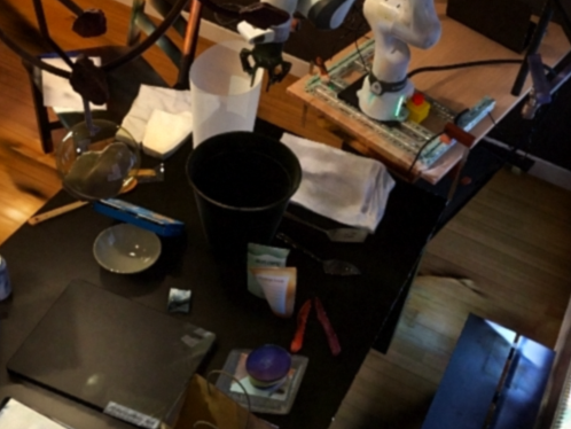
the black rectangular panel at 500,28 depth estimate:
2.89 metres
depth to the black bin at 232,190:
2.13 metres
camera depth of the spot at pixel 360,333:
1.98 metres
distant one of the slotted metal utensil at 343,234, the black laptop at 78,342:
the slotted metal utensil
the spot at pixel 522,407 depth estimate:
2.23 metres
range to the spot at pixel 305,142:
2.39 metres
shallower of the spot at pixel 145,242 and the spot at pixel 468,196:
the spot at pixel 145,242
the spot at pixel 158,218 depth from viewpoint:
2.03 metres
